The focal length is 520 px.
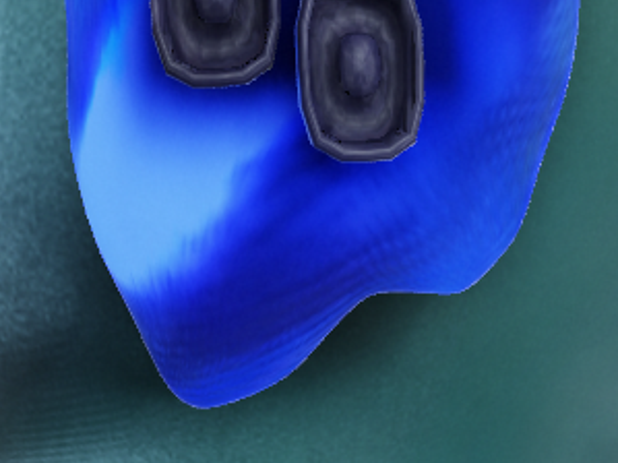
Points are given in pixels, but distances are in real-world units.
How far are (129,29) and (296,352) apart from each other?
4.04 inches

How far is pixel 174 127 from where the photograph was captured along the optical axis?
13.6cm

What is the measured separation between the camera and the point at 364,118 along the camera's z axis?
13.5 cm

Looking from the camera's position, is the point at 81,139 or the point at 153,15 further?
the point at 81,139

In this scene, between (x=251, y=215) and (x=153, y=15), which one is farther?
(x=251, y=215)

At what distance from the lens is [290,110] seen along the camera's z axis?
13.7 cm

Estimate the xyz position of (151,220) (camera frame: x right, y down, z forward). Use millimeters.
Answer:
(-43, -3, 137)

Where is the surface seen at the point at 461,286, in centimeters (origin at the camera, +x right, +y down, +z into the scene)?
(4.6, 1.6, 15.0)

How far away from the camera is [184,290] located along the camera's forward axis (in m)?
0.137

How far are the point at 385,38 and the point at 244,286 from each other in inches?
2.99

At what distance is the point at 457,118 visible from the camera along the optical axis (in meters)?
0.142

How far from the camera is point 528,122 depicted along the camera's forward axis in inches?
5.67

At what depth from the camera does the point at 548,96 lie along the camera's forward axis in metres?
0.141

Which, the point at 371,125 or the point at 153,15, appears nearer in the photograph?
the point at 153,15

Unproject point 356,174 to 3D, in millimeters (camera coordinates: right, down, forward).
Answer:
(13, -16, 142)

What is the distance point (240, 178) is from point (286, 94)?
0.085 ft

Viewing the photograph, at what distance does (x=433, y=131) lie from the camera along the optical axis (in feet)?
0.467

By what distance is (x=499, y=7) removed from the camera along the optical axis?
134 millimetres

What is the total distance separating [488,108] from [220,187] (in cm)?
8.0

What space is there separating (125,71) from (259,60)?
0.039m
